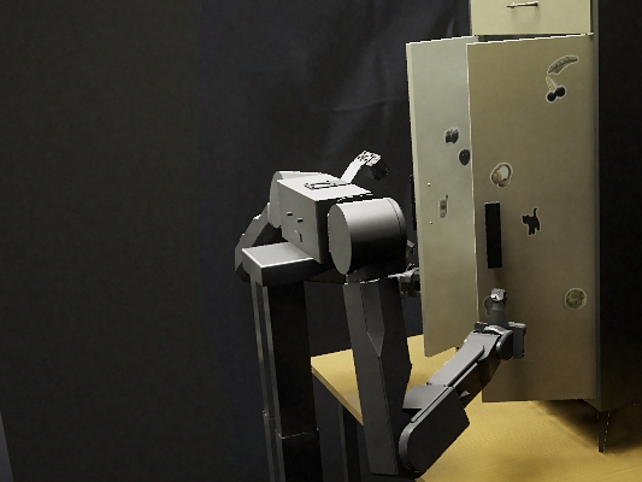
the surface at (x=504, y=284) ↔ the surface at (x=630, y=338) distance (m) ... 0.29
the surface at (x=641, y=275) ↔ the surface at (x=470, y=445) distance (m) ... 0.54
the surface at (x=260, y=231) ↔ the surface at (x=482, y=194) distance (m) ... 0.51
